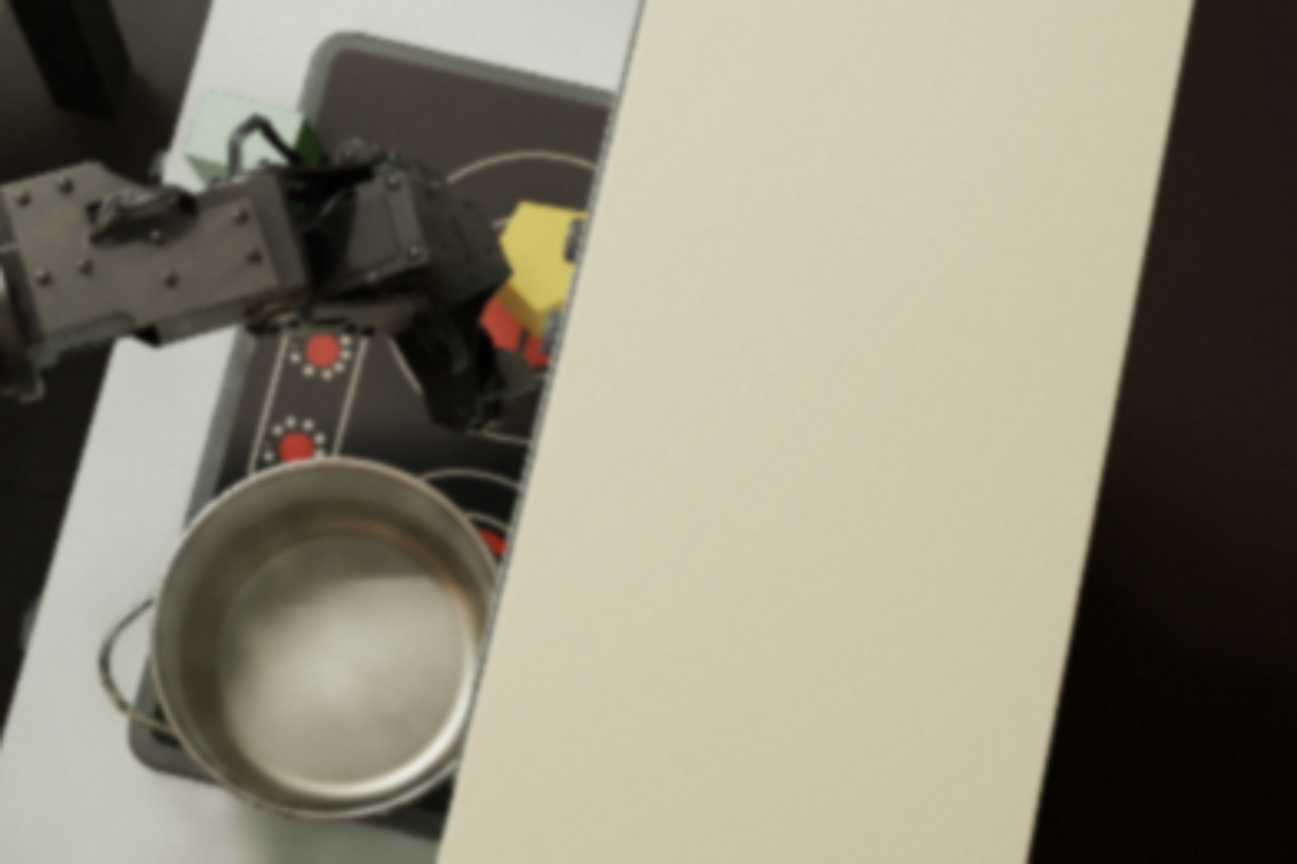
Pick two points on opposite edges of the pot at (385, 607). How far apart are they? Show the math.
Real span ~ 12.0 cm
Opposite edges: (219, 784), (437, 490)
Span in pixels = sqrt((437 - 219)**2 + (784 - 490)**2) = 366 px
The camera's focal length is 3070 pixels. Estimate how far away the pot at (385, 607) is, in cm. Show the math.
Distance = focal length * real span / span in pixels = 3070 * 12.0 / 366 = 100.7 cm
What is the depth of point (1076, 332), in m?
0.68
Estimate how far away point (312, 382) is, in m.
1.09
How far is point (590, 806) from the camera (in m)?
0.66
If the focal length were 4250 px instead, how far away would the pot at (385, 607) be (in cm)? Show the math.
Distance = focal length * real span / span in pixels = 4250 * 12.0 / 366 = 139.3 cm
